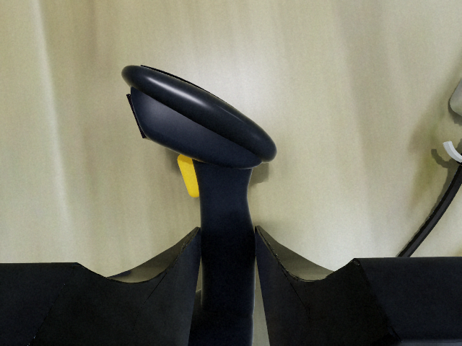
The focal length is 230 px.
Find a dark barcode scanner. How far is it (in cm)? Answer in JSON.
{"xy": [177, 113], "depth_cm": 11.4}
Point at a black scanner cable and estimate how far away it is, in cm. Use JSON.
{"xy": [439, 207], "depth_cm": 16.5}
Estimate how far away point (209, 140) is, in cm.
11.7
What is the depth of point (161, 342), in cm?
7.3
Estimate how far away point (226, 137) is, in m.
0.12
